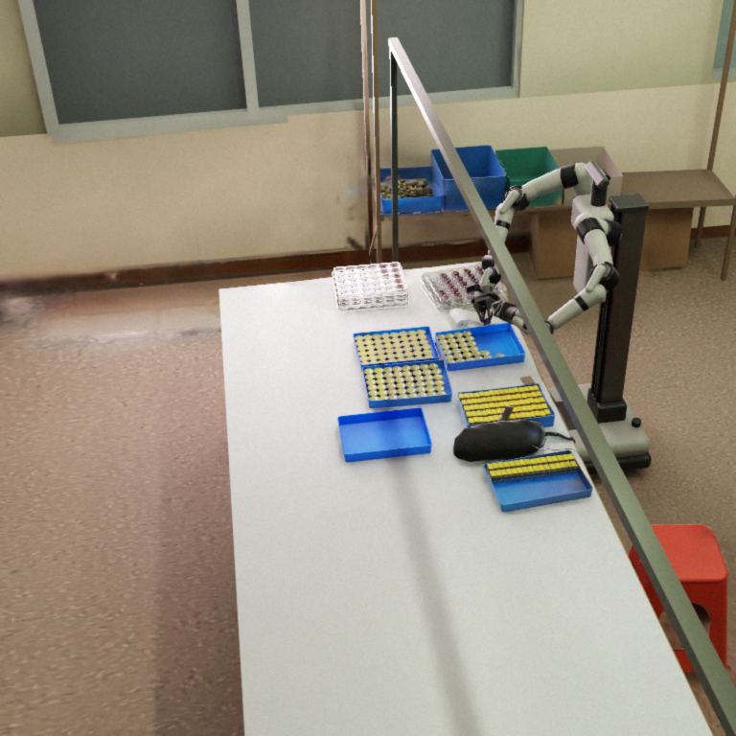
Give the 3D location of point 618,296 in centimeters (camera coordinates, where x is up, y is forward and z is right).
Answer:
(28.9, 432.4, 101.3)

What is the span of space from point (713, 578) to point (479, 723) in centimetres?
115.3

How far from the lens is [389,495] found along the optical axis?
3.546 meters

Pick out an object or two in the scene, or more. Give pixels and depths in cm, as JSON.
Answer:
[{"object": "clear plastic tray", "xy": [438, 281], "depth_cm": 457.6}, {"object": "black bag", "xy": [491, 438], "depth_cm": 363.9}, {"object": "blue tray", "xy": [574, 488], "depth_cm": 354.2}]

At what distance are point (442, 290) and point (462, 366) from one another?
506 mm

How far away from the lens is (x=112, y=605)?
4.160 m

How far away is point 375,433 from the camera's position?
12.506ft

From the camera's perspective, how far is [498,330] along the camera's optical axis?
430.8cm

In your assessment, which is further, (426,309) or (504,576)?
(426,309)

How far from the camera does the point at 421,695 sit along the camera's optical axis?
2891 millimetres

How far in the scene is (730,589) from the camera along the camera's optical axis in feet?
13.519

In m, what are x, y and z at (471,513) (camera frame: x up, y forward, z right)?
(-0.471, 3.466, 0.337)

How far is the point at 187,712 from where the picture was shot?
3.740 m

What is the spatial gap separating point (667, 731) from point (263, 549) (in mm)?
1307

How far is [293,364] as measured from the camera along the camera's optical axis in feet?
13.731

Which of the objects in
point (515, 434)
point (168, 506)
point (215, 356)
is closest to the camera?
point (515, 434)

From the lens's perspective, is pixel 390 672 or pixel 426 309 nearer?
pixel 390 672

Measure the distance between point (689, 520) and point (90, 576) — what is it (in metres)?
2.459
